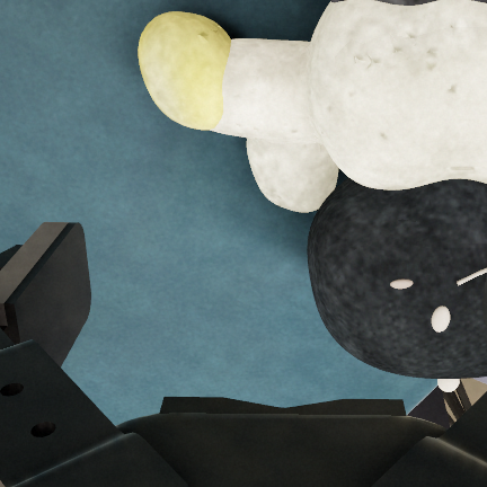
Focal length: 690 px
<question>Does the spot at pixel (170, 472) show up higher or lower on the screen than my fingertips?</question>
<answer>lower</answer>
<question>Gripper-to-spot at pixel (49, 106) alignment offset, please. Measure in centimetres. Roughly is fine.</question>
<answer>left by 8 cm and up by 1 cm</answer>
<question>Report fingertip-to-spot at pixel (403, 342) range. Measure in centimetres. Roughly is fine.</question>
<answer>6 cm</answer>
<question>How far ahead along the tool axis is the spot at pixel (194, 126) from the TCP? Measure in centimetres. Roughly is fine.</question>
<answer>6 cm</answer>
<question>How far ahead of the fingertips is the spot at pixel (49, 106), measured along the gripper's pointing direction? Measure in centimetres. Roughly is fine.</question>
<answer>9 cm</answer>
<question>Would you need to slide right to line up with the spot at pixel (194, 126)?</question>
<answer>no</answer>
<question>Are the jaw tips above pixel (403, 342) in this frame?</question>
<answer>yes</answer>
